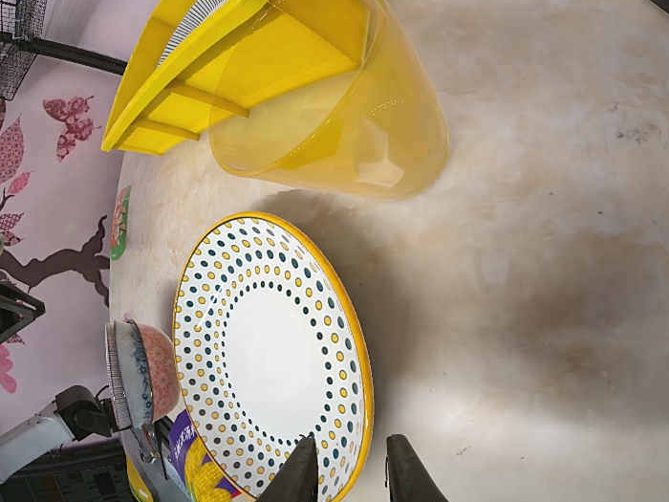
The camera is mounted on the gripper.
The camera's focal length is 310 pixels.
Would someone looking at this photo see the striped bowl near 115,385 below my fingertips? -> No.
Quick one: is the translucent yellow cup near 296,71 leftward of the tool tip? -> Yes.
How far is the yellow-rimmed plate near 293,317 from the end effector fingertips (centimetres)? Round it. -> 11 cm.
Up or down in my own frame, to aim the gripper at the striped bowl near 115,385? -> Down.
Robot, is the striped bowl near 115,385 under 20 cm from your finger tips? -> No.
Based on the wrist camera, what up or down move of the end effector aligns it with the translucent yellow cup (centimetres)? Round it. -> 13 cm up.
